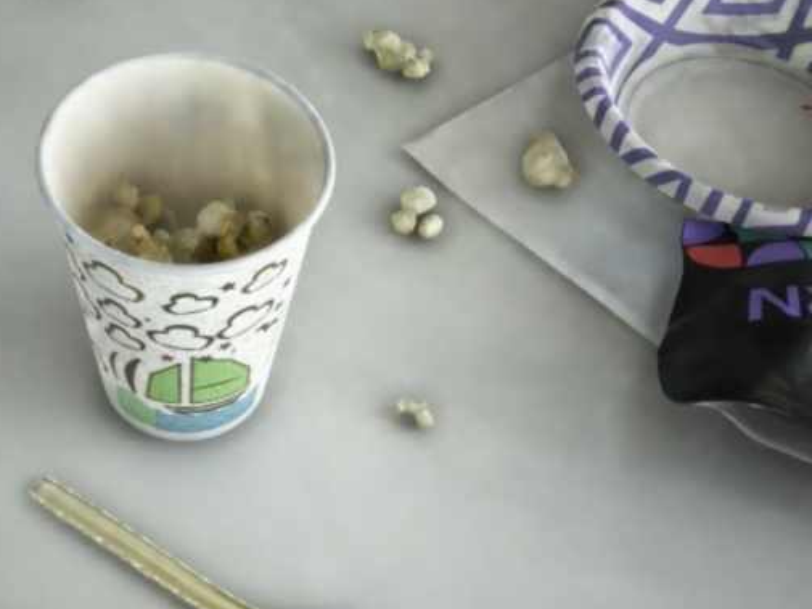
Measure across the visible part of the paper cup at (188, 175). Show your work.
Physical size ~ 12.4 cm
Endpoints: (148, 53), (261, 396)
Size in pixels = sqrt((261 - 148)**2 + (396 - 53)**2) = 361 px
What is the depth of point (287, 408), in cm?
52.5
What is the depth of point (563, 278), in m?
0.570
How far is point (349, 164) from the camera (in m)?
0.599
